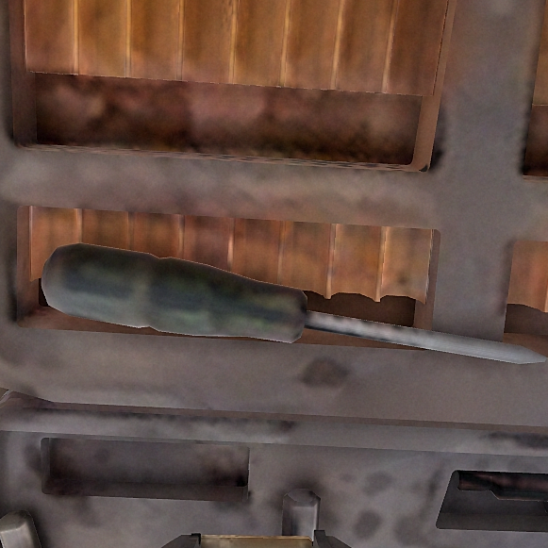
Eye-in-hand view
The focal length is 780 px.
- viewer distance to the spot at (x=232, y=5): 20 centimetres
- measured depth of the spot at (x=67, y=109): 22 centimetres
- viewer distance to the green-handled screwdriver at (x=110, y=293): 20 centimetres
